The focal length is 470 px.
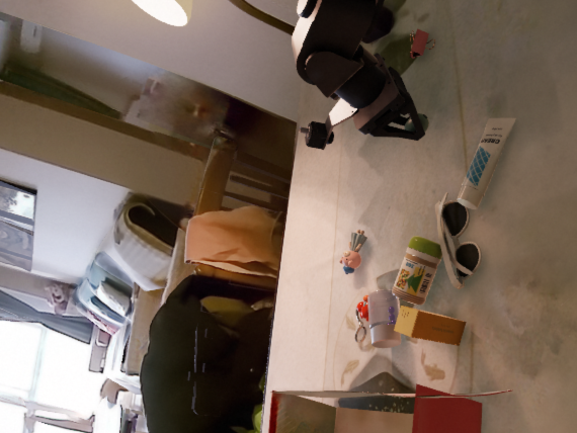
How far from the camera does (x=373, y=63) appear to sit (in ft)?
1.657

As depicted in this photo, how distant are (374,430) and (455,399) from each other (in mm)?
183

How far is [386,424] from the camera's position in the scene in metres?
0.543

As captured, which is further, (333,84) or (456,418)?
(333,84)

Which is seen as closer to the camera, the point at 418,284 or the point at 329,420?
the point at 418,284

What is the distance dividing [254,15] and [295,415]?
0.777 metres

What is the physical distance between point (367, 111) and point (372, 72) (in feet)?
0.151

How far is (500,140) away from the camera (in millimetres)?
508

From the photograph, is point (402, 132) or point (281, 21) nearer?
point (402, 132)

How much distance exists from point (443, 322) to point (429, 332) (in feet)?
0.072

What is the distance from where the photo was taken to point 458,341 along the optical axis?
0.487m

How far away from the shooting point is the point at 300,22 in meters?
0.494

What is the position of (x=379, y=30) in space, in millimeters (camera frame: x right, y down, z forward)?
(163, -340, 806)

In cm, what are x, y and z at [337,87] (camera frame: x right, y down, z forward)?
(5.3, -14.2, 50.2)

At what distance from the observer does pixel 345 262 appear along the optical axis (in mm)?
687

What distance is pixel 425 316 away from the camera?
0.461 m

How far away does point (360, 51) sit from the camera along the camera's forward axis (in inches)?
19.64
